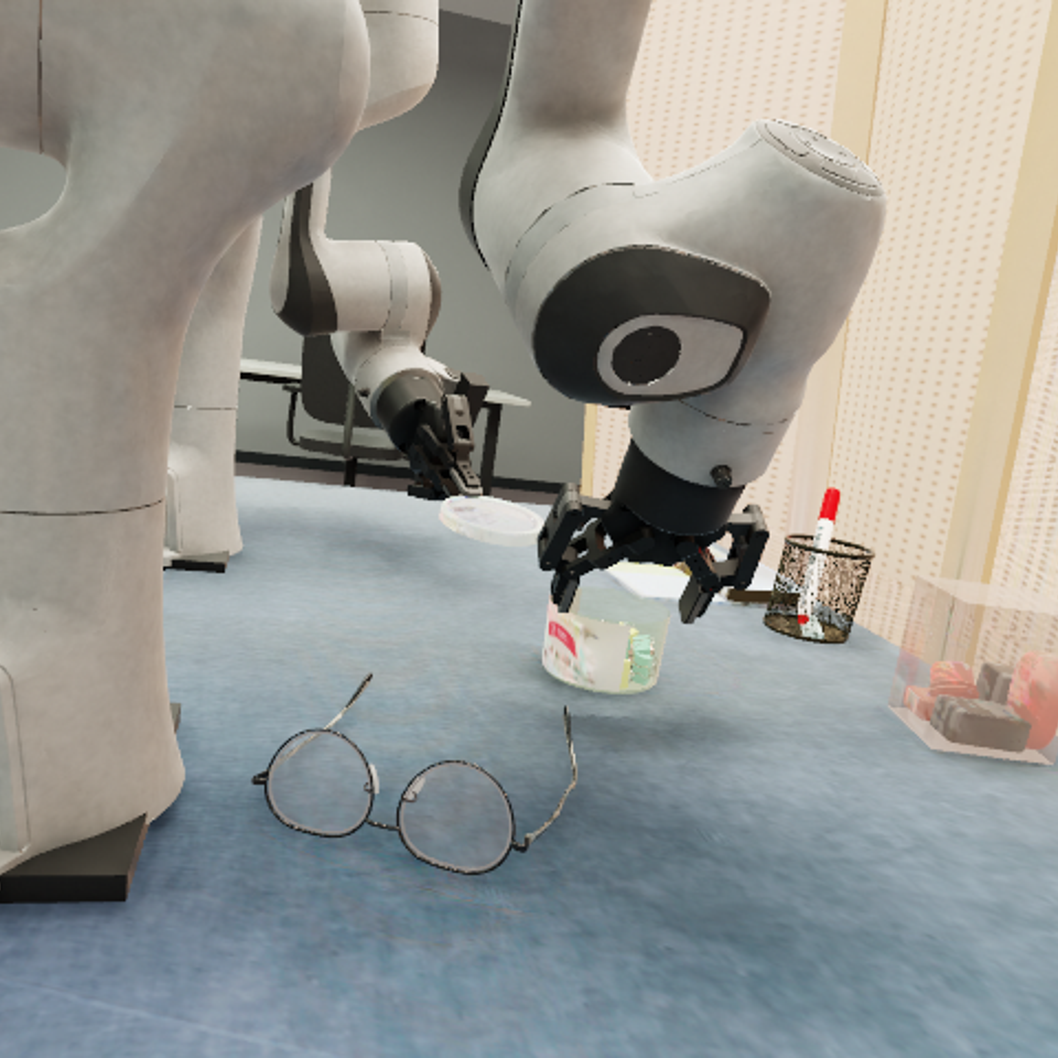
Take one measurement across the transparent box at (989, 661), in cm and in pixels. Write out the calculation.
True size ~ 13.0 cm
Edges: (969, 753), (1007, 586)
Size in the image = sqrt((1007 - 969)**2 + (753 - 586)**2) = 171 px
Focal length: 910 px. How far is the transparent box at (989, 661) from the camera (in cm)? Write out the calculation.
Distance = focal length * true size / size in the image = 910 * 13.0 / 171 = 69.2 cm
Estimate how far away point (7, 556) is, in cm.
35.1
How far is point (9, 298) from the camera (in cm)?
33.2
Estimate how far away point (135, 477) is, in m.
0.38
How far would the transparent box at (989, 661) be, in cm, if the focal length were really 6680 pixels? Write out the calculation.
Distance = focal length * true size / size in the image = 6680 * 13.0 / 171 = 507.8 cm
